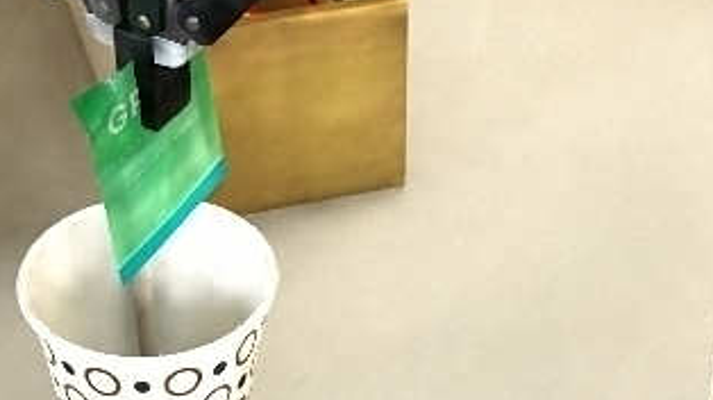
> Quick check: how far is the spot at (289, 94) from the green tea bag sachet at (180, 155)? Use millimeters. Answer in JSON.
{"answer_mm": 199}
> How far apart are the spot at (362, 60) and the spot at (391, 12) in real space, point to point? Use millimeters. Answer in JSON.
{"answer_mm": 24}
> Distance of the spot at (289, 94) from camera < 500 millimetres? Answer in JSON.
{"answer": false}
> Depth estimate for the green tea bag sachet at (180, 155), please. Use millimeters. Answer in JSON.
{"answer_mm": 786}
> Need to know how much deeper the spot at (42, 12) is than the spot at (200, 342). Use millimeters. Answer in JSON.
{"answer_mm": 272}
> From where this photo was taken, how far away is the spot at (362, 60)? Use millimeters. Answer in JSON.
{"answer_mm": 981}
